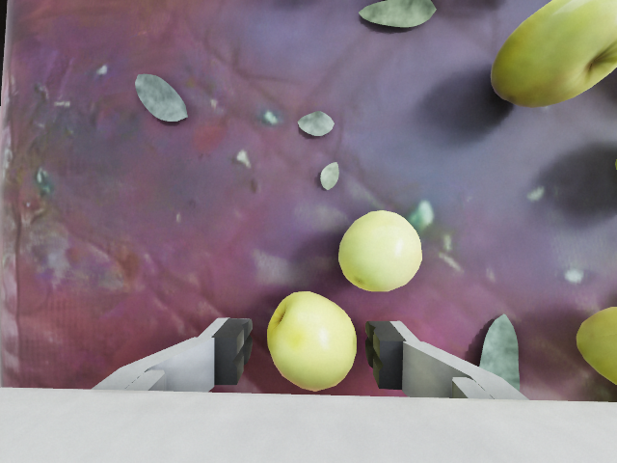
Q1. Aligning with the point at (526, 204). Lateral correction? Vertical correction? Report lengths in metres.
A1. right by 0.108, then up by 0.061

Q2. Based on the wrist camera, what up or down move of the end effector aligns it with the point at (219, 21)? Report lengths in metres.
A2. up by 0.163

Q3. By how much should the gripper move forward to bring its tips level with the leaf at (154, 94)? Report lengths in metres. Leave out the unit.
A3. 0.019

Q4. Does aligning the hand with the leaf at (154, 94) involve moving right?
A4. Nope.

Q5. tool tip to the point at (474, 116), in tool frame
Report lengths in metres.
A5. right by 0.084, then up by 0.105, then forward by 0.011

Q6. What distance along the pointing axis separates the jaws from the point at (219, 21)? Report lengths in metres. Leave out the unit.
A6. 0.020

Q7. Side offset from my fingertips to the point at (219, 21)? Report lengths in metres.
A7. left by 0.050

